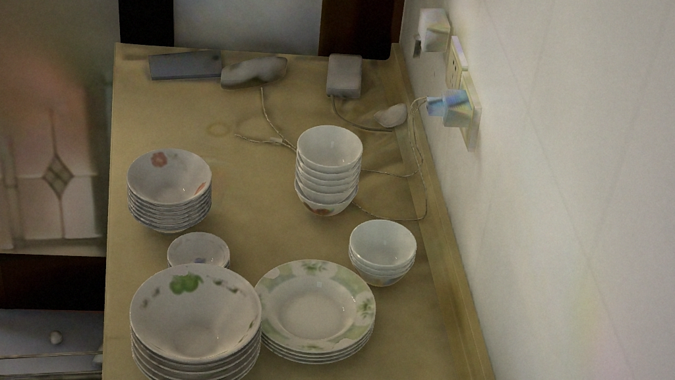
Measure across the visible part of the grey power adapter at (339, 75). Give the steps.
Physical span ≈ 6.9 cm
Edges: (327, 75), (361, 76)
Span in pixels = √((361 − 327)² + (76 − 75)²) = 34 px
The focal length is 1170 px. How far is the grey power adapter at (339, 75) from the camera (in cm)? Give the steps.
Distance = focal length × physical span / span in pixels = 1170 × 6.9 / 34 = 237.4 cm
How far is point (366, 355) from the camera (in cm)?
191.1
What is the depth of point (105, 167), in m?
2.752
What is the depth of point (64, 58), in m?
2.546
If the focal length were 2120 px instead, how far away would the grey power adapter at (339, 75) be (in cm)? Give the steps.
Distance = focal length × physical span / span in pixels = 2120 × 6.9 / 34 = 430.2 cm
